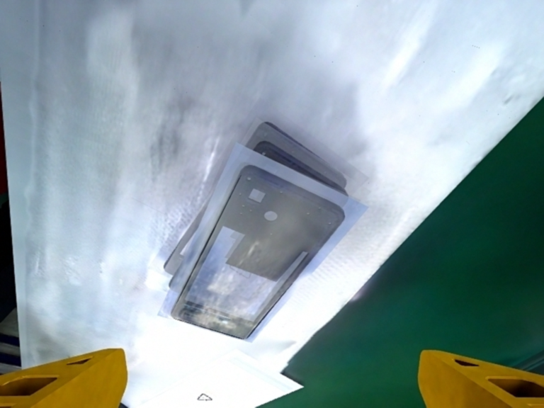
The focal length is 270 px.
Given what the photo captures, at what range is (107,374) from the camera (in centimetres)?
8.0

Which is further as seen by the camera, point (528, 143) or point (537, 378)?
point (528, 143)

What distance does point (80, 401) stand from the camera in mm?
68

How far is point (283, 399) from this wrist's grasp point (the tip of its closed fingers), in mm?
381

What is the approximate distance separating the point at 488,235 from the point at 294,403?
1.158 ft

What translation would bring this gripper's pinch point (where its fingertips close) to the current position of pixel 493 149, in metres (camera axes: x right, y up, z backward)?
(0.154, 0.093, -0.097)

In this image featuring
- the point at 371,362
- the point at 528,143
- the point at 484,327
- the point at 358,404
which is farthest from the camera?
the point at 358,404

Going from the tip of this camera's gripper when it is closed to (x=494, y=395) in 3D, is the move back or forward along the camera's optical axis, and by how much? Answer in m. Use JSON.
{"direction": "back", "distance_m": 0.032}

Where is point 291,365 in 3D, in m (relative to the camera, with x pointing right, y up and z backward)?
(0.025, -0.205, -0.343)

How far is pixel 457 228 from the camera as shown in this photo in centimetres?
22.4

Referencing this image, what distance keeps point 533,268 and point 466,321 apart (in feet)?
0.283

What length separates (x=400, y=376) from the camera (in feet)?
1.163

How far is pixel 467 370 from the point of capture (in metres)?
0.071

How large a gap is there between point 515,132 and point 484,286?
15.7cm

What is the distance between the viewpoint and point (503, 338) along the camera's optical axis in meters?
0.306

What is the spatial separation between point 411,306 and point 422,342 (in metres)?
0.071

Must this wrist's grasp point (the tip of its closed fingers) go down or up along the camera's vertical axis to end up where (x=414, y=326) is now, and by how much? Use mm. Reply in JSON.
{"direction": "down", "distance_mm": 79}

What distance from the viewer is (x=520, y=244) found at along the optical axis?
0.233 metres

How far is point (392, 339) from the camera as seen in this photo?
31.0 cm

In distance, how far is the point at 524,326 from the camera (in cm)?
29.3

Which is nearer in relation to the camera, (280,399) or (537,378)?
(537,378)

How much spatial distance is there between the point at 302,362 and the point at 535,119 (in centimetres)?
33.0

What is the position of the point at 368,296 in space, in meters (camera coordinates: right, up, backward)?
(0.097, -0.093, -0.271)

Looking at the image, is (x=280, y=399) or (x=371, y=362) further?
(x=280, y=399)

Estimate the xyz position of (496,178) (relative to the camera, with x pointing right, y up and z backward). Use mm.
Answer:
(166, 19, -199)

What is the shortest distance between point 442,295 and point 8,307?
0.627 meters

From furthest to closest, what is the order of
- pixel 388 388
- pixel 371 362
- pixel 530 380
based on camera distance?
pixel 388 388 → pixel 371 362 → pixel 530 380
